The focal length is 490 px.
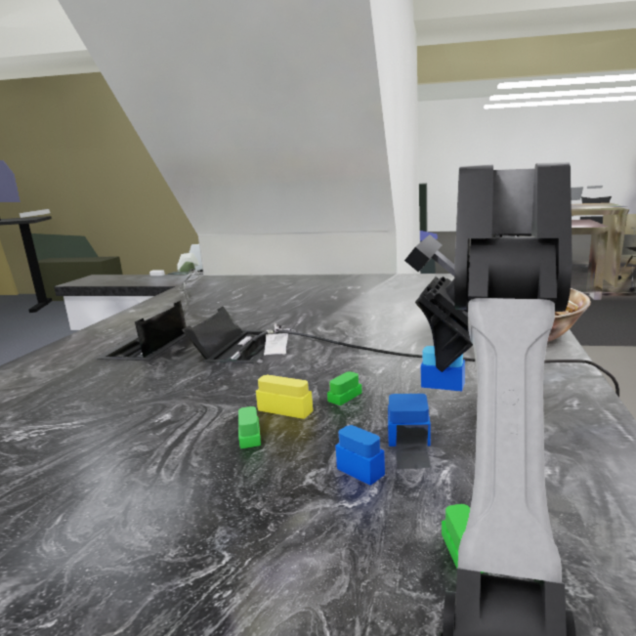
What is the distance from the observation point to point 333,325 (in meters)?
1.332

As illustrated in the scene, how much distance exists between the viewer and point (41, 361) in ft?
4.003

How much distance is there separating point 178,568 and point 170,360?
2.180 feet

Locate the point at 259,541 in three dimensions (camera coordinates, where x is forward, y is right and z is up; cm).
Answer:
(57.2, -6.4, -25.7)

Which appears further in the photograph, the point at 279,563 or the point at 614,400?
the point at 614,400

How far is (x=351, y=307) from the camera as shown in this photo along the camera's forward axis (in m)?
1.500

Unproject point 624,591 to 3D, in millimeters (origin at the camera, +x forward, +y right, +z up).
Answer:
(451, 300, -267)

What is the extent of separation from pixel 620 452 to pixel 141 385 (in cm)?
87.5

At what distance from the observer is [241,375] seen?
3.436 ft

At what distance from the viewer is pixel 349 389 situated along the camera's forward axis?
89.3cm

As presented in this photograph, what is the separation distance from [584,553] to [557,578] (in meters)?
0.260

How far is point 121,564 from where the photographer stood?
22.16 inches

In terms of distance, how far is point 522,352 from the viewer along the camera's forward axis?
0.351 meters

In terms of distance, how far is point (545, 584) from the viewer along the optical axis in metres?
0.293

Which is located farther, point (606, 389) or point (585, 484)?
point (606, 389)

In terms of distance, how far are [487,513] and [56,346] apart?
1.271 m

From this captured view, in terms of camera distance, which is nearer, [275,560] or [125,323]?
[275,560]
